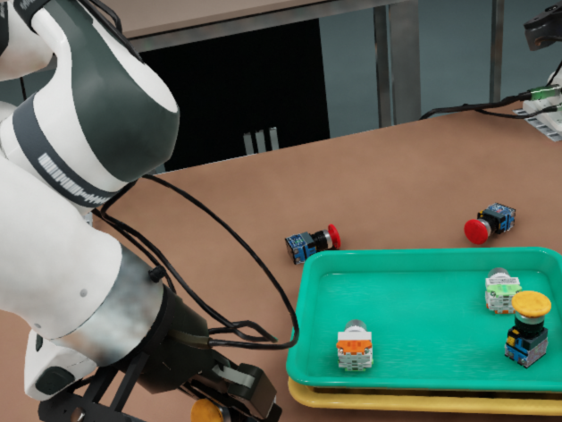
Query: What is the distance between the red button near 302,247 and the surface at 263,21, measured point to point?
Result: approx 87.3cm
Query: Work out which of the surface at 213,291 and the green button near 496,279 is closer to the camera.
Result: Should be the green button near 496,279.
Query: What is the distance between the camera and the yellow button near 527,330?
Result: Somewhere near 73.5cm.
Query: Tell me how far it is between the yellow button near 527,330 and the surface at 257,21.
Result: About 118.6cm, straight-line.
Query: What's the depth to the red button near 302,247?
Result: It's roughly 102.0cm from the lens.
Query: Not the pixel distance, the real one: how far is the surface at 251,337 from the green button near 496,279?
Result: ~36.4cm
Query: Distance of the surface at 257,21 from the lens?
Result: Maybe 170.7cm.
Query: what is distance of the surface at 145,216 to the camera
Result: The camera is 121.4cm from the surface at 145,216.
